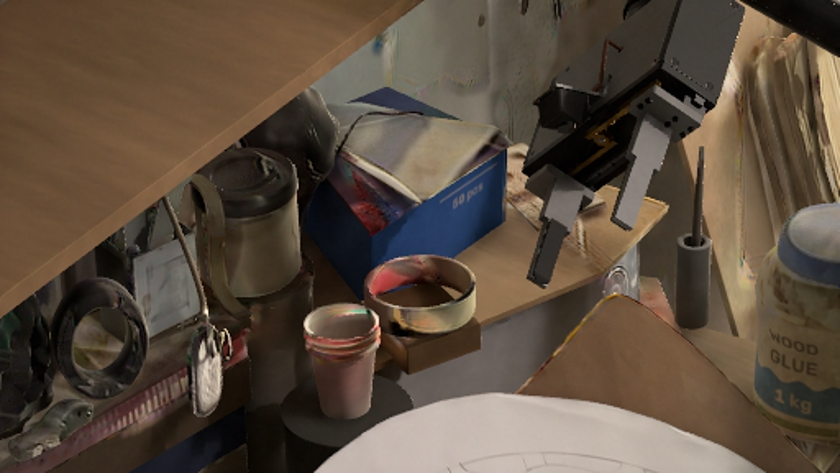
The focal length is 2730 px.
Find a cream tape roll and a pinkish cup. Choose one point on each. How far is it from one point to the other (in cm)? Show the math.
Cream tape roll: at (402, 273), depth ≈ 186.5 cm
Pinkish cup: at (350, 326), depth ≈ 178.2 cm
Gap in the image plane ≈ 4.7 cm
Depth gap = 186.5 - 178.2 = 8.3 cm
Distance = √(gap in the image plane² + depth gap²) = √(4.7² + 8.3²) = 9.5 cm
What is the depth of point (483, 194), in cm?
194.2
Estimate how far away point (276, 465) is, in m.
1.878
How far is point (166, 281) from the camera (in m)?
1.730
